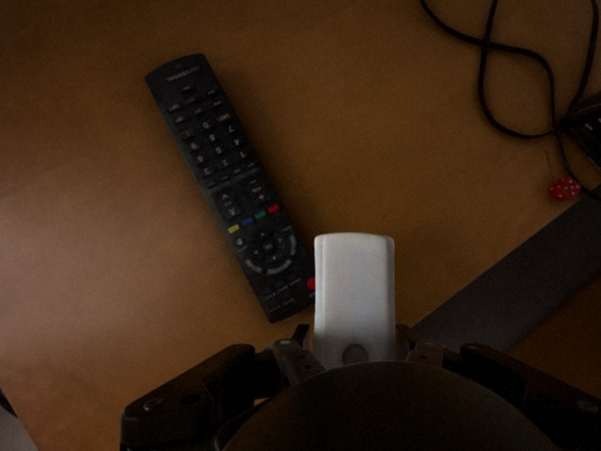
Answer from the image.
**Between pixel (x=25, y=167) and the small red die near (x=563, y=189), what's closest to the camera?**
the small red die near (x=563, y=189)

**Pixel (x=421, y=40) vs pixel (x=256, y=368), which is nearer the lens?**
pixel (x=256, y=368)

**Say which is nearer to the lens: pixel (x=447, y=222) or pixel (x=325, y=250).**
pixel (x=325, y=250)

**Estimate depth: the black remote control near (x=238, y=169).**
22.3 centimeters

